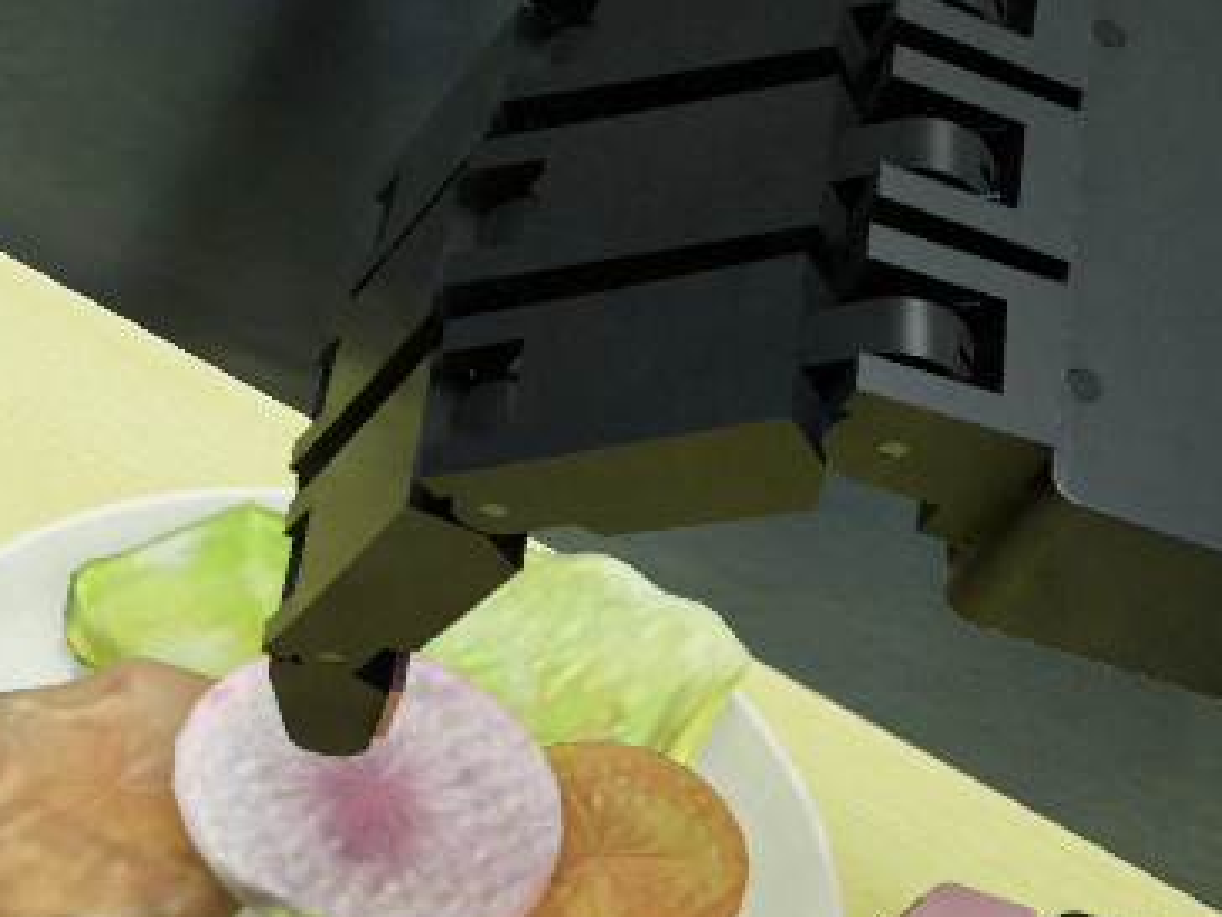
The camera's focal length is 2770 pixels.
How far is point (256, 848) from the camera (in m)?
0.576
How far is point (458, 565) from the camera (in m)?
0.419
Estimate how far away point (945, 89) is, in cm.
40.3
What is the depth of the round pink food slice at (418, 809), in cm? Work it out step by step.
Actual size ≈ 8.2 cm
Endpoints: (178, 809), (560, 809)
Apparent size = 560 − 178 = 382 px
Depth = focal length × actual size / apparent size = 2770 × 8.2 / 382 = 59.5 cm
